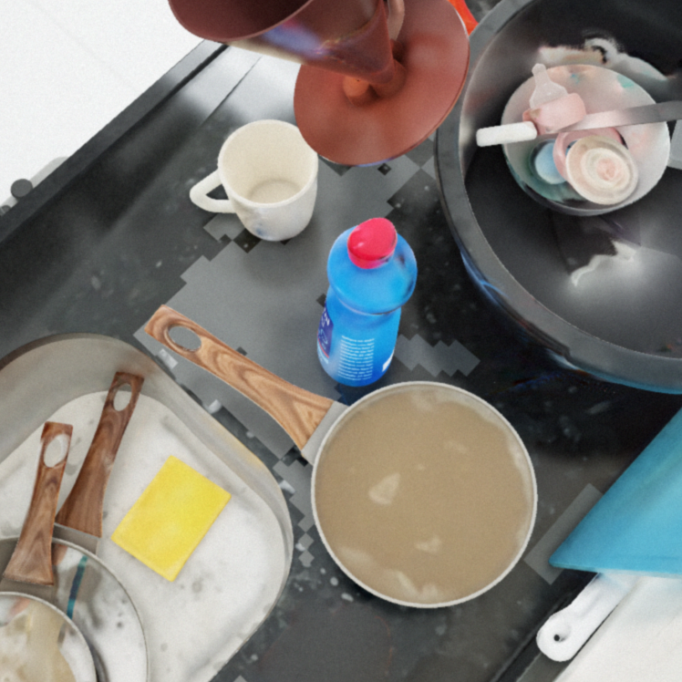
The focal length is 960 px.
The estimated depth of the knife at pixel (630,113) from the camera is 88.6 cm.
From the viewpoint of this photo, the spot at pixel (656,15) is 86.8 cm away.
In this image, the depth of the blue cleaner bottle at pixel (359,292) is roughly 66.1 cm.
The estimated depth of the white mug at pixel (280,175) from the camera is 91.0 cm.
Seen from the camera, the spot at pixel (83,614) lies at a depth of 92.9 cm.
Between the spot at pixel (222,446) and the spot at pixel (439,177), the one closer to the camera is the spot at pixel (439,177).
